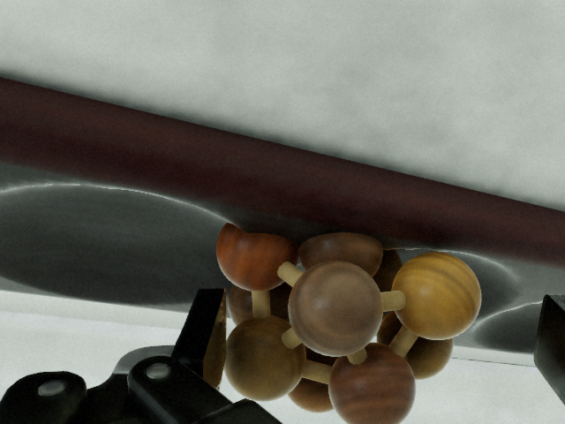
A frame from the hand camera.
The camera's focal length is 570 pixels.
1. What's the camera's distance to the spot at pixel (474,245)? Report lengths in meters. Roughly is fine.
0.16
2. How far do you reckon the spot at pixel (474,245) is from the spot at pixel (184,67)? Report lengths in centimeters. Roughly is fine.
10
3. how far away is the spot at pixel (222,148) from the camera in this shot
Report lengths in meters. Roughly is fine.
0.14
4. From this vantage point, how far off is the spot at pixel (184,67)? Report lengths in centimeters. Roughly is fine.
12
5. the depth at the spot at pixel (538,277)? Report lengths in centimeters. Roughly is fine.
19
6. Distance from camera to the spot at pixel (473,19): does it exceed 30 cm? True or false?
False.
